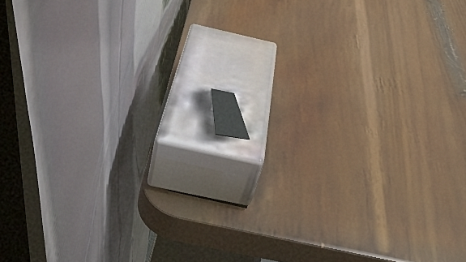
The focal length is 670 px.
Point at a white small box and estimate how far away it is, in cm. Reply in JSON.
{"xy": [228, 71], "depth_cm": 49.3}
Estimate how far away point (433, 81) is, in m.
0.649
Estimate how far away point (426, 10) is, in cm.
76.2
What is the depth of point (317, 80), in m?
0.596
